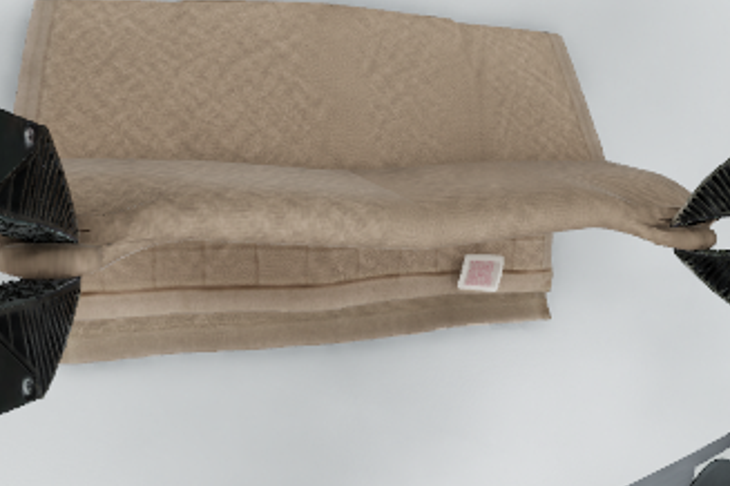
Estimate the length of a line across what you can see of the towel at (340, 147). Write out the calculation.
True size ~ 19.8 cm
Endpoints: (340, 5), (340, 343)
Size in pixels = 343 - 5 = 338 px
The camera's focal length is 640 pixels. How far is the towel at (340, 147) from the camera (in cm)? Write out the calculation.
Distance from the camera = focal length * true size / size in pixels = 640 * 19.8 / 338 = 37.5 cm
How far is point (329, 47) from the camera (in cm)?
33.7
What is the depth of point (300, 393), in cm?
39.5
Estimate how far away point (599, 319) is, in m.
0.461
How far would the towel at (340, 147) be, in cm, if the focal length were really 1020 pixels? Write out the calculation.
Distance from the camera = focal length * true size / size in pixels = 1020 * 19.8 / 338 = 59.8 cm
